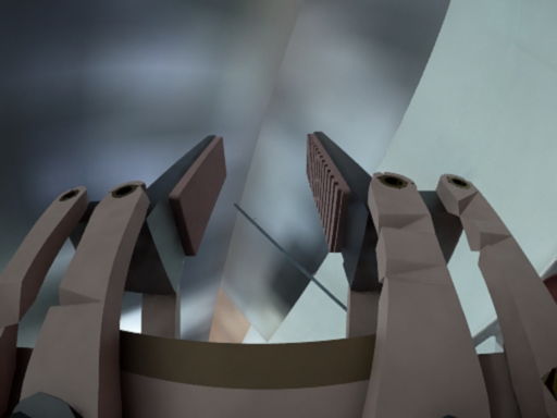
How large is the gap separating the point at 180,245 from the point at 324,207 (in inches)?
1.67

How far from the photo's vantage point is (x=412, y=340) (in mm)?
17

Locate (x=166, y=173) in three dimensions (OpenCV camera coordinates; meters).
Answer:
(-0.032, -0.010, 0.065)

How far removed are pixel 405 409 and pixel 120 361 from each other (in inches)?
1.08

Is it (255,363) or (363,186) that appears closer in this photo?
(255,363)

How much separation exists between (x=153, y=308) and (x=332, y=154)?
6.8 centimetres

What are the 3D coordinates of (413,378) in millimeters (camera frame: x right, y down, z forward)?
(11, 13, 14)

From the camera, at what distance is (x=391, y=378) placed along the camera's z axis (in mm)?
14

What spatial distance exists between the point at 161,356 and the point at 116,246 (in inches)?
0.66

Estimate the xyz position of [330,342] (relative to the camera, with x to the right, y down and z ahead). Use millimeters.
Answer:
(5, 14, 22)

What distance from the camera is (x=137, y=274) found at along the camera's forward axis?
0.164 feet

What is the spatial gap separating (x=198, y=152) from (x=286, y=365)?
0.246ft

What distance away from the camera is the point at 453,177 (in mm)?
47

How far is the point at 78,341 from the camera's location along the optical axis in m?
0.016

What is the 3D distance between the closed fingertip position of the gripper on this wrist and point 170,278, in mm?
71

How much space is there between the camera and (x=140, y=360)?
20 mm

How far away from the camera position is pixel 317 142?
0.296 ft

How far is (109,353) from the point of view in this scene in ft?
0.056

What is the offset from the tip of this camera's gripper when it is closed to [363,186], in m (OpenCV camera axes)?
(0.026, 0.019, -0.053)

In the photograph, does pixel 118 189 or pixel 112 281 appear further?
pixel 118 189

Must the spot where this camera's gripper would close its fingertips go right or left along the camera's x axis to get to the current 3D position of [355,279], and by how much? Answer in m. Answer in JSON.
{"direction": "right", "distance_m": 0.024}

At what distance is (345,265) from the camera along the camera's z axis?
2.37 inches

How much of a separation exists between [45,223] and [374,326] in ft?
0.239

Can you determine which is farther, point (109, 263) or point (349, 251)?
point (349, 251)
